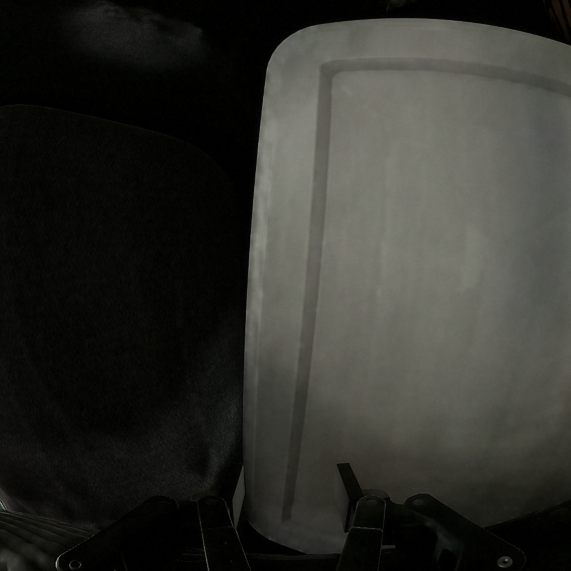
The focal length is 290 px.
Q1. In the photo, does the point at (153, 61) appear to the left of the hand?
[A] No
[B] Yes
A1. B

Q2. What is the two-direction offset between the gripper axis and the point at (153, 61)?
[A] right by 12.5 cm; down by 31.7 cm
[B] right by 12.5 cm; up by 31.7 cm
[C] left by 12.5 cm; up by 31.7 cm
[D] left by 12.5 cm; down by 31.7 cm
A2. C

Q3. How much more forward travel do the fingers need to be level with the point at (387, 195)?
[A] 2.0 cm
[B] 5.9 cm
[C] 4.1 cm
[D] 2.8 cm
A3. C

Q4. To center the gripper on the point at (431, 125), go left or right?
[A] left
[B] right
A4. B

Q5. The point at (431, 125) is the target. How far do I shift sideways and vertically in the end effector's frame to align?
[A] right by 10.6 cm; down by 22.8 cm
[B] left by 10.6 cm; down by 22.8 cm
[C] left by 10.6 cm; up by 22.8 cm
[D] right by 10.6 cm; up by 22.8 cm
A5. D

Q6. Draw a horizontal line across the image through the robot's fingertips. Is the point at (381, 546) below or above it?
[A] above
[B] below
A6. B

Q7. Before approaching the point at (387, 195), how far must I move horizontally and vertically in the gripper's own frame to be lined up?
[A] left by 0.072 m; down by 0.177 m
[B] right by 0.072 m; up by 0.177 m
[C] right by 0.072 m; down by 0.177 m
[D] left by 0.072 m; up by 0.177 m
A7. B

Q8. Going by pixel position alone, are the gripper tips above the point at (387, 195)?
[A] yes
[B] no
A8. B

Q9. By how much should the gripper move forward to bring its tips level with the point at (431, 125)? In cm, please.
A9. 1.4 cm.

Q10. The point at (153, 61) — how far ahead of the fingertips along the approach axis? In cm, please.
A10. 2.1 cm.

